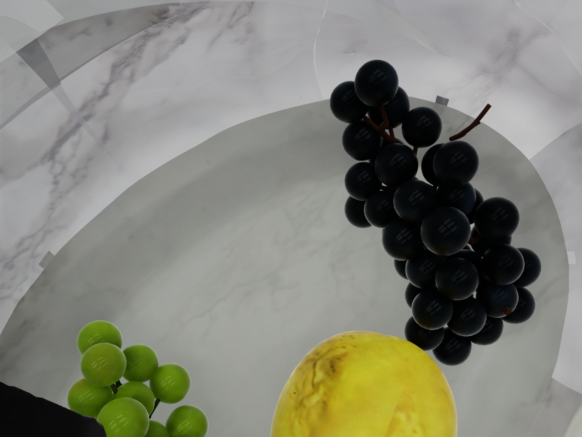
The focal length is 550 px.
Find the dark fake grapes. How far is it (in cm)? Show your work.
Location: (410, 231)
Edge pixels: (386, 61), (476, 344)
Apparent size = sqrt((476 - 386)**2 + (344 - 61)**2) = 297 px
Real size ~ 12.7 cm
Depth = focal length * real size / apparent size = 550 * 12.7 / 297 = 23.5 cm
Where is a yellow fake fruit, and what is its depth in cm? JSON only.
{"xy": [377, 400], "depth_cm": 19.6}
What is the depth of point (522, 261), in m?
0.228
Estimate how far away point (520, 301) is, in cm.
24.7
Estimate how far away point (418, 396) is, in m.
0.199
